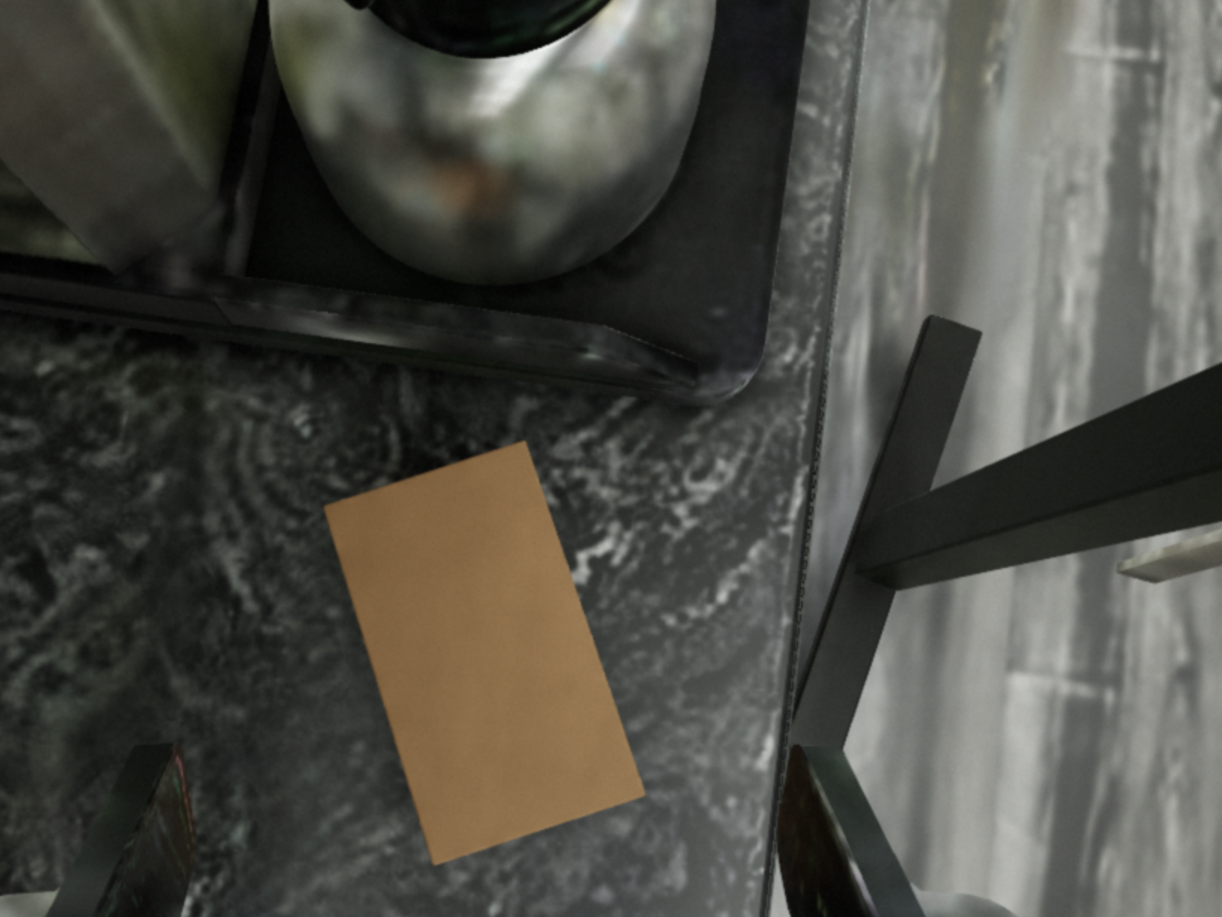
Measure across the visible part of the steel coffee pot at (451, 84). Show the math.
Physical size ≈ 15.4 cm
Edge pixels: (271, 29), (713, 29)
Apparent size = 713 - 271 = 442 px
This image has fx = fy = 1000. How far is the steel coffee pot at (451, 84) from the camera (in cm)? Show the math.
Depth = focal length × physical size / apparent size = 1000 × 15.4 / 442 = 34.8 cm
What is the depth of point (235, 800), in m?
0.422
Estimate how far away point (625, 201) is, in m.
0.389
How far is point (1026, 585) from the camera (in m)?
1.284
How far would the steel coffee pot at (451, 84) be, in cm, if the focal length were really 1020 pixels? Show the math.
Depth = focal length × physical size / apparent size = 1020 × 15.4 / 442 = 35.5 cm
